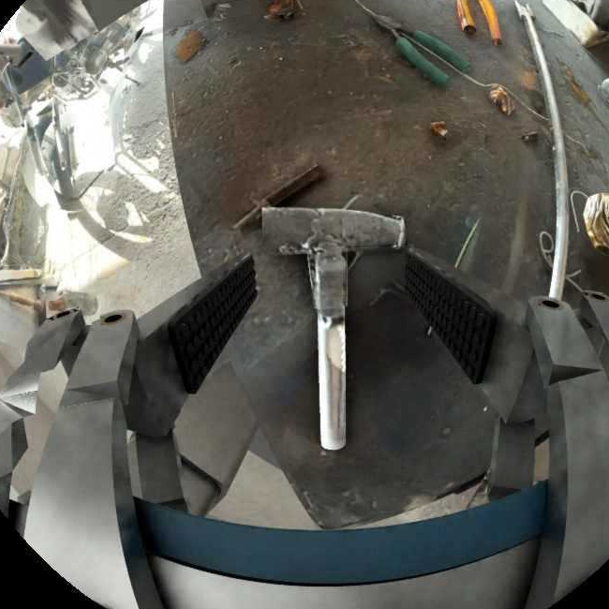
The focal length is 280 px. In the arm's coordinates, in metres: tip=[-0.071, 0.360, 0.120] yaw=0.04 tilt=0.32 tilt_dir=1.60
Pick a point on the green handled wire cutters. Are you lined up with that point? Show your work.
Green handled wire cutters: at (379, 22)
Spot straight below the gripper: (329, 274)
Gap right in the picture ≈ 0.064 m
Gap up in the picture ≈ 0.269 m
Picture right, in the arm's axes = (cos(yaw), sin(yaw)) = (cos(0.04), sin(0.04)) = (0.999, 0.040)
Picture up, in the arm's axes = (-sin(yaw), cos(yaw)) = (-0.040, 0.999)
Move = gap right · picture right + gap up · picture up = 0.064 · (0.999, 0.040) + 0.269 · (-0.040, 0.999) = (0.053, 0.271) m
Target = tip + move = (-0.071, 0.360) + (0.053, 0.271) = (-0.018, 0.631) m
Distance to move = √(0.053² + 0.271²) = 0.276 m
Lined up (within 0.02 m)? 0.276 ≥ 0.02, so no
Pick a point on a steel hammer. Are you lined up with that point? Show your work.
Steel hammer: at (310, 226)
Spot straight below the gripper: (329, 274)
Gap right in the picture ≈ -0.012 m
Gap up in the picture ≈ 0.033 m
Picture right, in the arm's axes = (cos(yaw), sin(yaw)) = (cos(0.04), sin(0.04)) = (0.999, 0.040)
Picture up, in the arm's axes = (-sin(yaw), cos(yaw)) = (-0.040, 0.999)
Move = gap right · picture right + gap up · picture up = -0.012 · (0.999, 0.040) + 0.033 · (-0.040, 0.999) = (-0.013, 0.032) m
Target = tip + move = (-0.071, 0.360) + (-0.013, 0.032) = (-0.084, 0.392) m
Distance to move = √((-0.013)² + 0.032²) = 0.035 m
Lined up (within 0.02 m)? 0.035 ≥ 0.02, so no
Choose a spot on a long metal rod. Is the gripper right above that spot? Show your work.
Long metal rod: at (558, 154)
Spot straight below the gripper: (329, 274)
Gap right in the picture ≈ 0.235 m
Gap up in the picture ≈ 0.114 m
Picture right, in the arm's axes = (cos(yaw), sin(yaw)) = (cos(0.04), sin(0.04)) = (0.999, 0.040)
Picture up, in the arm's axes = (-sin(yaw), cos(yaw)) = (-0.040, 0.999)
Move = gap right · picture right + gap up · picture up = 0.235 · (0.999, 0.040) + 0.114 · (-0.040, 0.999) = (0.230, 0.123) m
Target = tip + move = (-0.071, 0.360) + (0.230, 0.123) = (0.159, 0.483) m
Distance to move = √(0.230² + 0.123²) = 0.261 m
Lined up (within 0.02 m)? 0.261 ≥ 0.02, so no
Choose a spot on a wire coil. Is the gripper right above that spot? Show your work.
Wire coil: at (599, 205)
Spot straight below the gripper: (329, 274)
Gap right in the picture ≈ 0.260 m
Gap up in the picture ≈ 0.057 m
Picture right, in the arm's axes = (cos(yaw), sin(yaw)) = (cos(0.04), sin(0.04)) = (0.999, 0.040)
Picture up, in the arm's axes = (-sin(yaw), cos(yaw)) = (-0.040, 0.999)
Move = gap right · picture right + gap up · picture up = 0.260 · (0.999, 0.040) + 0.057 · (-0.040, 0.999) = (0.257, 0.067) m
Target = tip + move = (-0.071, 0.360) + (0.257, 0.067) = (0.186, 0.427) m
Distance to move = √(0.257² + 0.067²) = 0.266 m
Lined up (within 0.02 m)? 0.266 ≥ 0.02, so no
